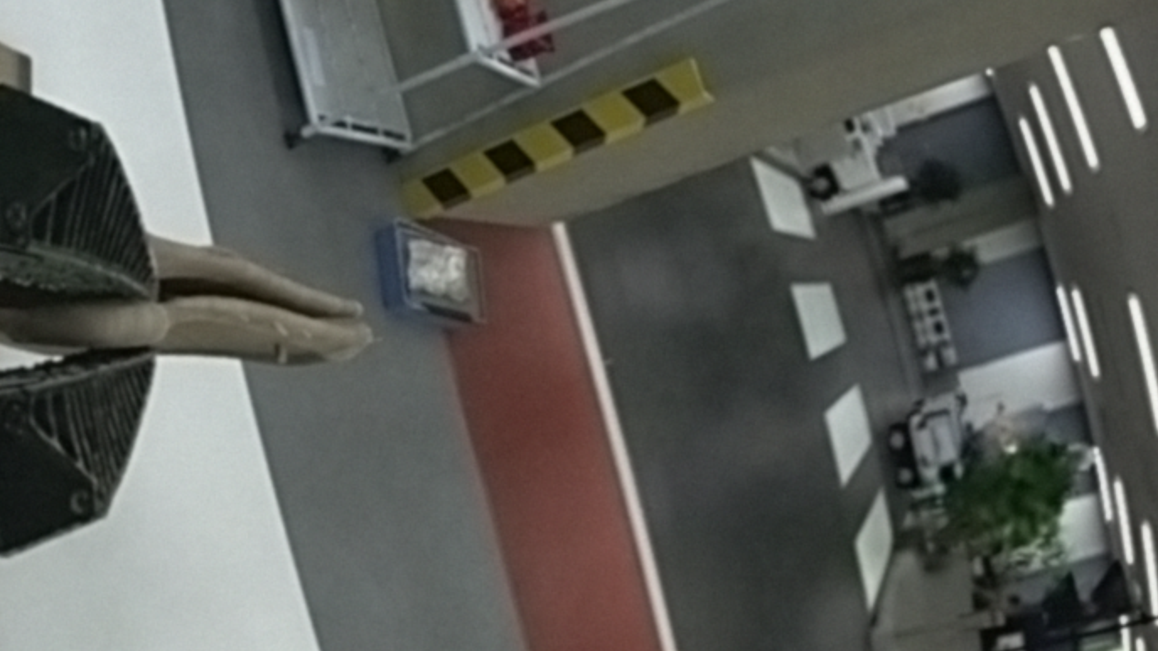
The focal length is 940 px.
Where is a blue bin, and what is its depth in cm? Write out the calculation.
Position in the image: (412, 280)
Endpoints: (425, 229), (434, 323)
Size in pixels = sqrt((434 - 425)^2 + (323 - 229)^2) = 94 px
Real size ≈ 22.8 cm
Depth = focal length * real size / size in pixels = 940 * 22.8 / 94 = 228.0 cm
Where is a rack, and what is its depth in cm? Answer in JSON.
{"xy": [327, 59], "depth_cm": 207.4}
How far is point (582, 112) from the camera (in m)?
2.062
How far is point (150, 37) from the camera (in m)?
0.588
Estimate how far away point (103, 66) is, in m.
0.548
